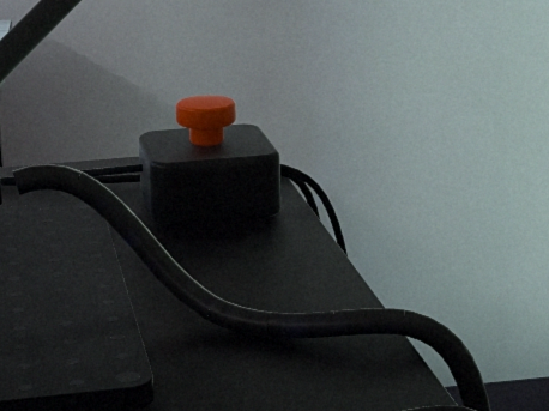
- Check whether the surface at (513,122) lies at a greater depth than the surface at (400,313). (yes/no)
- Yes
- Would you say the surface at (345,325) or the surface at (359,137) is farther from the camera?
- The surface at (359,137)
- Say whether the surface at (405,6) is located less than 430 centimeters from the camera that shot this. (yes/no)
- Yes
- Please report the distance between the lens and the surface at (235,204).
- 97.0 centimeters
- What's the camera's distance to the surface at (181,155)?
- 97.0 centimeters
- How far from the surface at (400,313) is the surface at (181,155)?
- 25.7 centimeters
